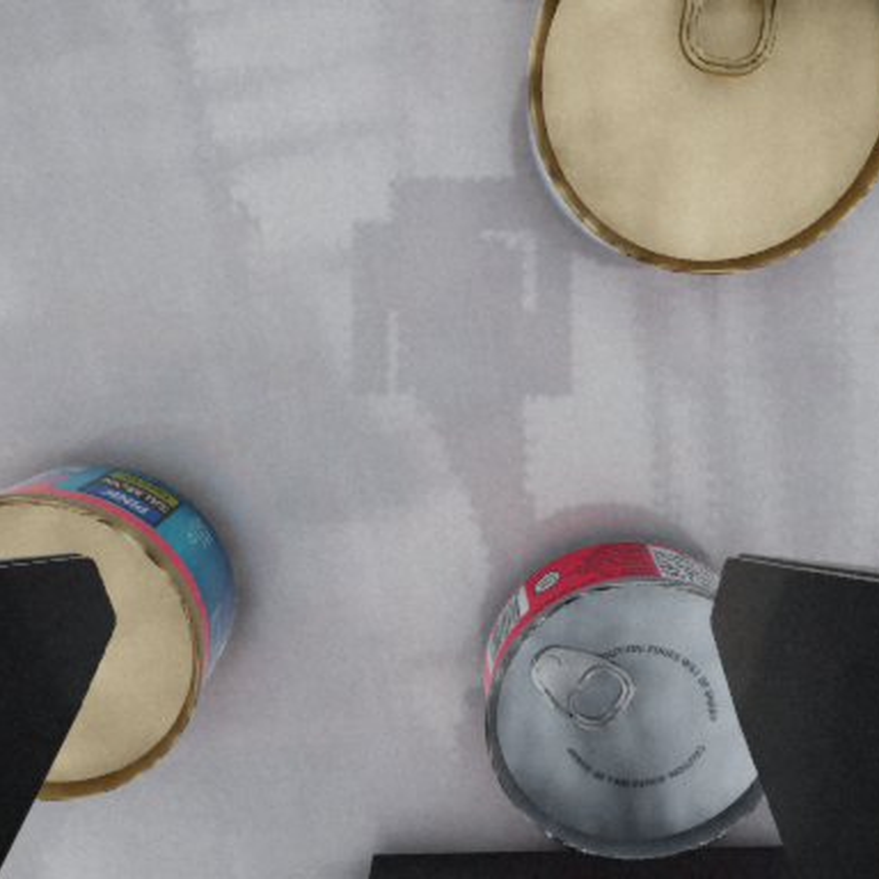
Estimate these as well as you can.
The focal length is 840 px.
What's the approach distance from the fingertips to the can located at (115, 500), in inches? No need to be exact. Approximately 4 in.
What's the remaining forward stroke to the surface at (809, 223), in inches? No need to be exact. 5 in from the fingertips.
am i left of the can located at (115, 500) no
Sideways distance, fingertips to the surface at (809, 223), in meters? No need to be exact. Just about 0.09 m right.
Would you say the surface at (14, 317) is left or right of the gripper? Looks like left.
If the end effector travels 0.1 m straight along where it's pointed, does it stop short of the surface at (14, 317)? yes
